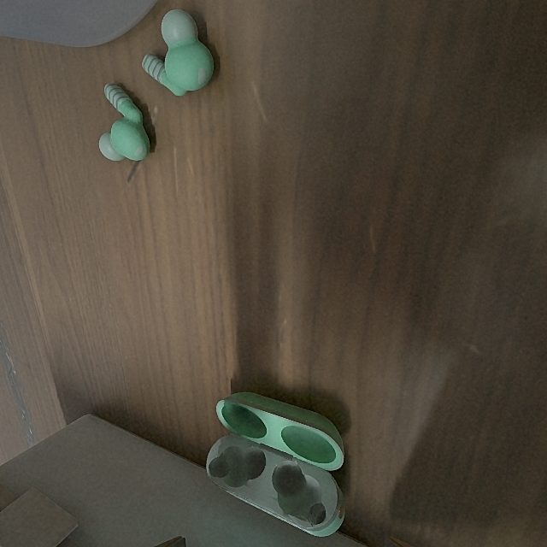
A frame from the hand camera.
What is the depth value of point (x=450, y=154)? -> 9.6 centimetres
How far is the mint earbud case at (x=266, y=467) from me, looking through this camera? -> 14.5 centimetres
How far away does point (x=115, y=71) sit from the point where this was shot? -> 14.5 centimetres
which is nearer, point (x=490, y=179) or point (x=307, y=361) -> point (x=490, y=179)
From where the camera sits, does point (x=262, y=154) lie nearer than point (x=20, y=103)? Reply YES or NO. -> YES
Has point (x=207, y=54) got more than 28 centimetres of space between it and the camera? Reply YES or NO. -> NO
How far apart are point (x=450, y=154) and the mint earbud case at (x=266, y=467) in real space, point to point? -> 13.4 centimetres
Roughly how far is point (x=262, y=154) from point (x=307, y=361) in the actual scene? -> 8.3 centimetres
